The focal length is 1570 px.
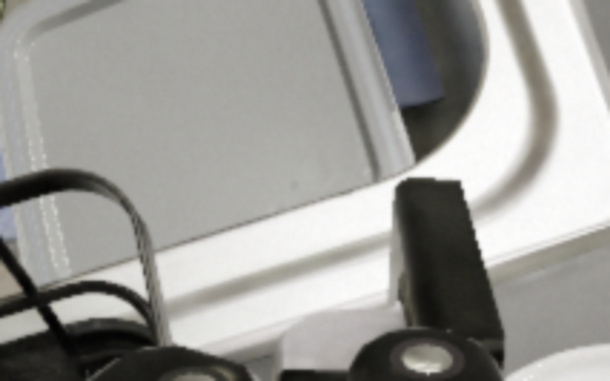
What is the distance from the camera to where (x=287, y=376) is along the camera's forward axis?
130mm

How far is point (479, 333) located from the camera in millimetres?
132

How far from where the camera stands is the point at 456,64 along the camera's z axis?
2.094 feet

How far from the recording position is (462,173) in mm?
492

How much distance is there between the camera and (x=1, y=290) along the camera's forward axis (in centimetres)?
65.4

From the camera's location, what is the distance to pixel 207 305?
0.485 meters

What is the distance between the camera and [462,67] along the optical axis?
63.4 cm

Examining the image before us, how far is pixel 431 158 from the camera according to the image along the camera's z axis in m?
0.496

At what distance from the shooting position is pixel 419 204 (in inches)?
6.14
